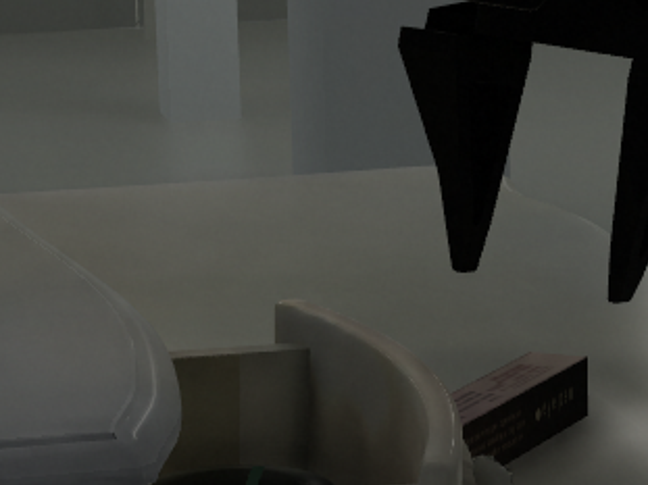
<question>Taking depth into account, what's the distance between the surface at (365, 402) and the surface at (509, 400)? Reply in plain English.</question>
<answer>Around 18.6 cm, point to point.</answer>
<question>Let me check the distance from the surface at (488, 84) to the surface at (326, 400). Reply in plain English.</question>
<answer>20.7 cm</answer>
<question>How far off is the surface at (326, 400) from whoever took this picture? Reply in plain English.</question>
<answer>Maybe 69.6 cm.</answer>
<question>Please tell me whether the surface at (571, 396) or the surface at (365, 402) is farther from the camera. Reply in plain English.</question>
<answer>That's the surface at (571, 396).</answer>
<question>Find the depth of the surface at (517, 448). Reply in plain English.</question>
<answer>That's 85.8 cm.</answer>
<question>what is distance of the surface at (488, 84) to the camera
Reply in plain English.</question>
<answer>The surface at (488, 84) sits about 87.6 cm away.</answer>
